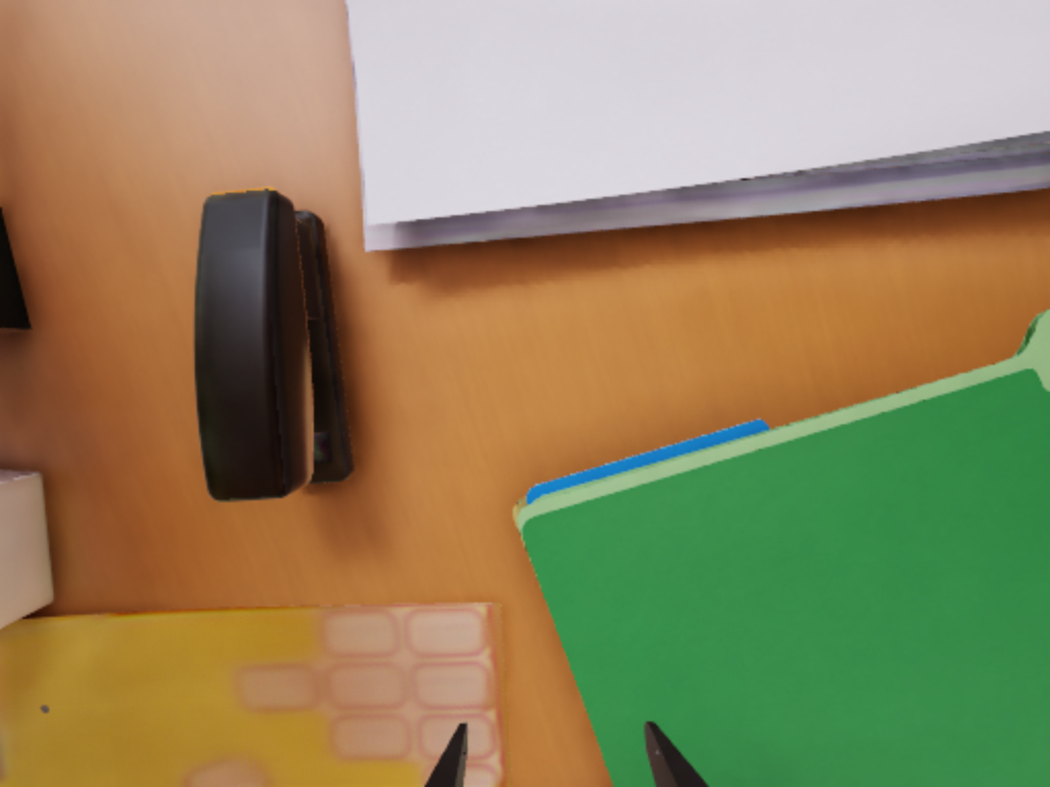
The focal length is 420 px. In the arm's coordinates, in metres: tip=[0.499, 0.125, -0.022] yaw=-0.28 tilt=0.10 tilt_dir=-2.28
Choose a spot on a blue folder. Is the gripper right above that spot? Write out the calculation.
Blue folder: pixel (597, 472)
Spot straight below the gripper: (551, 573)
Offset right in the picture ≈ 0.018 m
Offset up in the picture ≈ 0.043 m
Picture right, in the arm's axes = (cos(yaw), sin(yaw)) = (cos(-0.28), sin(-0.28)) = (0.961, -0.276)
Picture up, in the arm's axes = (-sin(yaw), cos(yaw)) = (0.276, 0.961)
Move = offset right · picture right + offset up · picture up = 0.018 · (0.961, -0.276) + 0.043 · (0.276, 0.961) = (0.029, 0.036) m
Goal = tip + move = (0.499, 0.125) + (0.029, 0.036) = (0.528, 0.161) m
Distance to move = √(0.029² + 0.036²) = 0.046 m
Lined up (within 0.02 m)? 0.046 ≥ 0.02, so no
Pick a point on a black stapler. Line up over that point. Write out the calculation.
Black stapler: pixel (259, 419)
Spot straight below the gripper: (551, 573)
Offset right in the picture ≈ -0.104 m
Offset up in the picture ≈ 0.067 m
Picture right, in the arm's axes = (cos(yaw), sin(yaw)) = (cos(-0.28), sin(-0.28)) = (0.961, -0.276)
Picture up, in the arm's axes = (-sin(yaw), cos(yaw)) = (0.276, 0.961)
Move = offset right · picture right + offset up · picture up = -0.104 · (0.961, -0.276) + 0.067 · (0.276, 0.961) = (-0.081, 0.093) m
Goal = tip + move = (0.499, 0.125) + (-0.081, 0.093) = (0.418, 0.218) m
Distance to move = √((-0.081)² + 0.093²) = 0.123 m
Lined up before moving (within 0.02 m)? 0.123 ≥ 0.02, so no
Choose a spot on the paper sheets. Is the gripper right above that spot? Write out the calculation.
Paper sheets: pixel (1005, 152)
Spot straight below the gripper: (551, 573)
Offset right in the picture ≈ 0.176 m
Offset up in the picture ≈ 0.168 m
Picture right, in the arm's axes = (cos(yaw), sin(yaw)) = (cos(-0.28), sin(-0.28)) = (0.961, -0.276)
Picture up, in the arm's axes = (-sin(yaw), cos(yaw)) = (0.276, 0.961)
Move = offset right · picture right + offset up · picture up = 0.176 · (0.961, -0.276) + 0.168 · (0.276, 0.961) = (0.216, 0.113) m
Goal = tip + move = (0.499, 0.125) + (0.216, 0.113) = (0.715, 0.238) m
Distance to move = √(0.216² + 0.113²) = 0.244 m
Lined up (within 0.02 m)? 0.244 ≥ 0.02, so no
